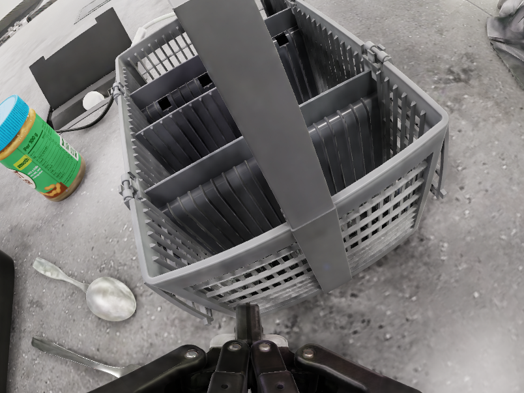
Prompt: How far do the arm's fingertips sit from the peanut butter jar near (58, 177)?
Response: The distance from the fingertips to the peanut butter jar near (58, 177) is 29.1 centimetres.

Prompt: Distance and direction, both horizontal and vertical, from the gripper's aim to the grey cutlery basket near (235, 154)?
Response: Relative to where the gripper currently aims, the grey cutlery basket near (235, 154) lies 0.6 centimetres to the left and 8.9 centimetres up.

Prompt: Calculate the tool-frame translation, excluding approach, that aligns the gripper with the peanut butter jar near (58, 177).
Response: The in-plane displacement from the gripper axis to the peanut butter jar near (58, 177) amounts to 21.5 centimetres to the left and 4.8 centimetres up.

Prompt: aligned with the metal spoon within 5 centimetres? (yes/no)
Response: no

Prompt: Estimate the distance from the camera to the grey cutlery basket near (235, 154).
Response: Seen from the camera, the grey cutlery basket near (235, 154) lies at a depth of 17.8 centimetres.

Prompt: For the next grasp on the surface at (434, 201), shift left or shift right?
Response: To bring the tool in line with the surface at (434, 201), nudge it right.

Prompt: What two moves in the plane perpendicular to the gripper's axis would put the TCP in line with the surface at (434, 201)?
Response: The in-plane displacement from the gripper axis to the surface at (434, 201) amounts to 14.1 centimetres to the right and 5.2 centimetres up.

